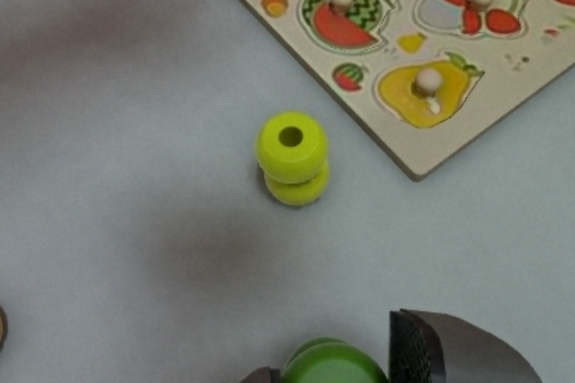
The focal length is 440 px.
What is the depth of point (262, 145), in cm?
18.4
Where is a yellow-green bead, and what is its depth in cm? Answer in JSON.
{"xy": [280, 137], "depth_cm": 19.0}
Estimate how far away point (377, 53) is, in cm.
25.0
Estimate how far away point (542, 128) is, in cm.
23.2
